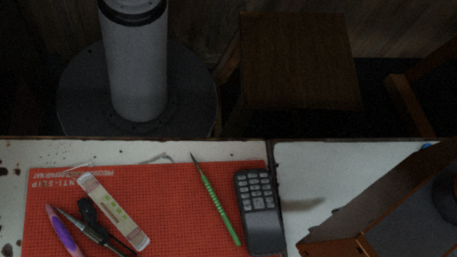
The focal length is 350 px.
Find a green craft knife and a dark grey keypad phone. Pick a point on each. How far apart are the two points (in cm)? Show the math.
Green craft knife: at (206, 181), depth: about 44.6 cm
Dark grey keypad phone: at (259, 184), depth: about 44.7 cm
Difference in the image plane: about 6.7 cm
Depth difference = 44.7 - 44.6 = 0.1 cm
Total distance = sqrt(difference in the image plane^2 + depth difference^2) = sqrt(6.7^2 + 0.1^2) = 6.7 cm
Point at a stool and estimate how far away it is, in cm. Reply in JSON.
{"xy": [416, 122], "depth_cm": 157.5}
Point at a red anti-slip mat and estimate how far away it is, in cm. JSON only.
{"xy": [177, 216], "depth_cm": 43.3}
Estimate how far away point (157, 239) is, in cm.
42.0
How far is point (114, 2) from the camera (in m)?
0.748
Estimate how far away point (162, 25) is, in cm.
81.7
